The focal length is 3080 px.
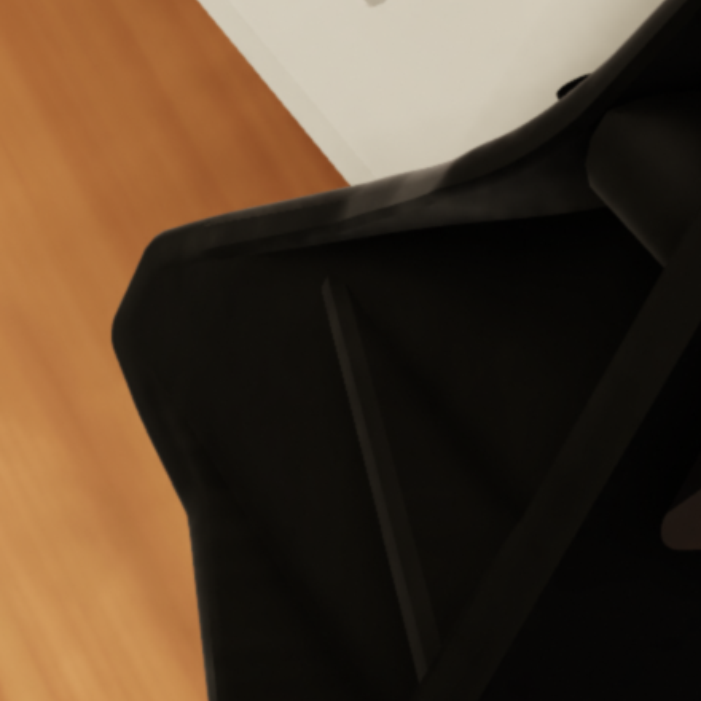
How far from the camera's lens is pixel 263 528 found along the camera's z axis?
0.254 meters

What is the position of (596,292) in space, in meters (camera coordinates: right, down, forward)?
(0.017, -0.004, 0.219)

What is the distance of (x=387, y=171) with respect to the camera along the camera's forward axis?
286mm

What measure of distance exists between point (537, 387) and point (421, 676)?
0.026 metres

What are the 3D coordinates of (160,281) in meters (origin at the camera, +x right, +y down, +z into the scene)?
(-0.017, -0.006, 0.270)

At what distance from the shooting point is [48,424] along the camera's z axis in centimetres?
47.4

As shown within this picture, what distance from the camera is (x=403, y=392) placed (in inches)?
9.25

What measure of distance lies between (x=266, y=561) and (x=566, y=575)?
6.4cm

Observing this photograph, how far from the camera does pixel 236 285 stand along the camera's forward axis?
259 mm

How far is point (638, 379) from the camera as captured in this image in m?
0.185

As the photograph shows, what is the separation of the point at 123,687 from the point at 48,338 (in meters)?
0.064

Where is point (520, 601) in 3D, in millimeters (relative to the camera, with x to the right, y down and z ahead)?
(11, 16, 194)

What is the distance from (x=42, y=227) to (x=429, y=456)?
0.275 meters

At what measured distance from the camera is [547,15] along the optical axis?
268 millimetres

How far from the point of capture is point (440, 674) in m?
0.201

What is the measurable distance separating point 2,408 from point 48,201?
1.59 inches

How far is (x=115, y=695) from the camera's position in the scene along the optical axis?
0.446 meters
